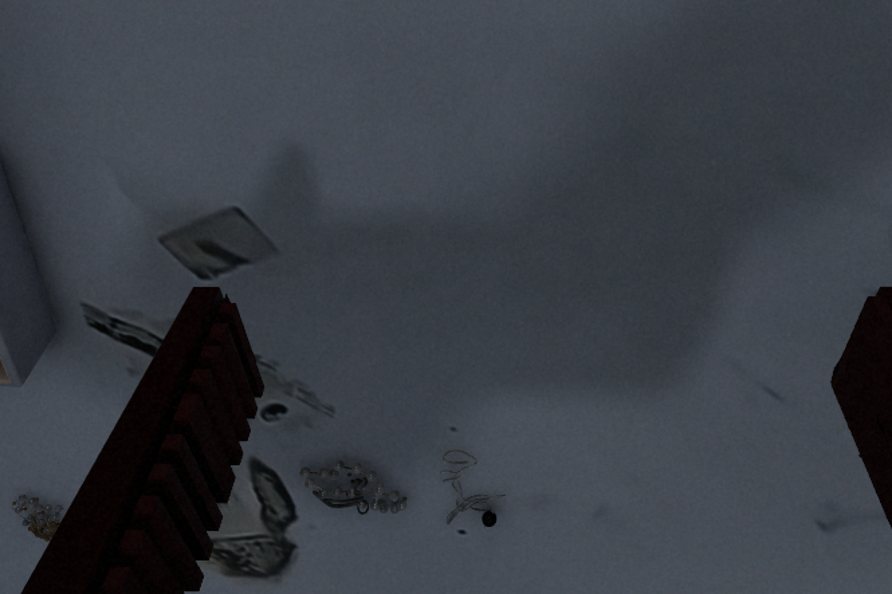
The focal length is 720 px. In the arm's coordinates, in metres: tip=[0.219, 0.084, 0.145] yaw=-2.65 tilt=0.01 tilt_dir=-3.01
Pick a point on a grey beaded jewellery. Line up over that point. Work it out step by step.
Grey beaded jewellery: at (396, 510)
Where the gripper would land: (531, 71)
Gap right in the image ~ -0.054 m
Gap up in the image ~ -0.206 m
Image right, in the arm's axes = (cos(yaw), sin(yaw)) = (cos(-2.65), sin(-2.65)) = (-0.882, -0.472)
Image up, in the arm's axes = (-sin(yaw), cos(yaw)) = (0.472, -0.882)
Move = gap right * image right + gap up * image up = -0.054 * (-0.882, -0.472) + (-0.206) * (0.472, -0.882) = (-0.050, 0.207) m
Goal = tip + move = (0.219, 0.084) + (-0.050, 0.207) = (0.169, 0.291) m
Distance to move = sqrt((-0.050)**2 + 0.207**2) = 0.213 m
Lined up already (within 0.02 m)? 0.213 >= 0.02, so no
